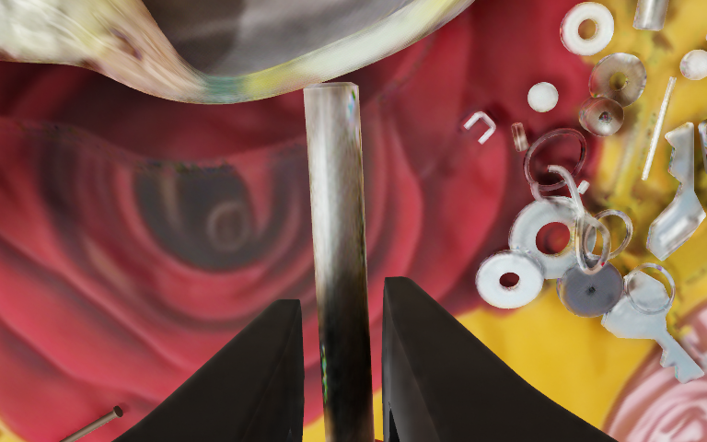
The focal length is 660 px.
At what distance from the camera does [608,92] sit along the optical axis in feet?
0.65

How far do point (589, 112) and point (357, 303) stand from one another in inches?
5.68

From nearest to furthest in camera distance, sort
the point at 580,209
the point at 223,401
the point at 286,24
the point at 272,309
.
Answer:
1. the point at 223,401
2. the point at 272,309
3. the point at 286,24
4. the point at 580,209

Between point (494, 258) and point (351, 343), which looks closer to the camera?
point (351, 343)

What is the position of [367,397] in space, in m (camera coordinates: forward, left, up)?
(0.077, -0.002, -0.021)

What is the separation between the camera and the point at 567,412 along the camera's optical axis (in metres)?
0.04

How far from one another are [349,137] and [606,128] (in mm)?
147

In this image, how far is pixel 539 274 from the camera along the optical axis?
21.4 centimetres

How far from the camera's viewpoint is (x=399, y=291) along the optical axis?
6.6 cm

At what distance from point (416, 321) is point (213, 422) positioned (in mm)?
20

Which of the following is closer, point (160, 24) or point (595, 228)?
point (160, 24)

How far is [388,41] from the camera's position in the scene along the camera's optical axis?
0.448 feet

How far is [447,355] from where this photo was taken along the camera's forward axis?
0.154 feet

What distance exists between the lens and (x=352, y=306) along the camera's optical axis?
0.07 metres

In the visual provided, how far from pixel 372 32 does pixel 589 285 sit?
124 millimetres

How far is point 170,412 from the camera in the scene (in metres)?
0.04

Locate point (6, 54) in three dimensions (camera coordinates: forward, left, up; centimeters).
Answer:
(14.0, 7.4, 3.5)
